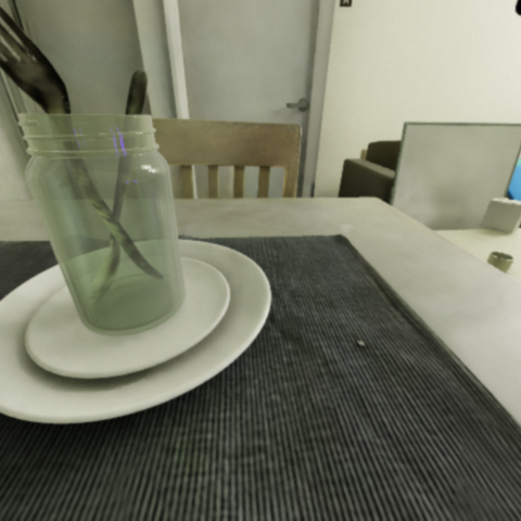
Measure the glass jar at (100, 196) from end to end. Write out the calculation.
Actual size ≈ 12.7 cm
Edges: (89, 113), (120, 336)
Apparent size = √((120 - 89)² + (336 - 113)²) = 225 px
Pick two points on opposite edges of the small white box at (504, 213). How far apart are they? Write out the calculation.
Actual size ≈ 14.2 cm
Edges: (501, 231), (508, 198)
Apparent size = √((508 - 501)² + (231 - 198)²) = 34 px
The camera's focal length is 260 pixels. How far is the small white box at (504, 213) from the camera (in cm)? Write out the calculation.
Distance from the camera = focal length · actual size / apparent size = 260 · 14.2 / 34 = 108.6 cm
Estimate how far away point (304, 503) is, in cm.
11.2
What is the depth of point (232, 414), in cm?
14.5
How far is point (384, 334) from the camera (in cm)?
20.0
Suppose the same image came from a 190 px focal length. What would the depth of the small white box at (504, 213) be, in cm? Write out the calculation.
Distance from the camera = focal length · actual size / apparent size = 190 · 14.2 / 34 = 79.4 cm
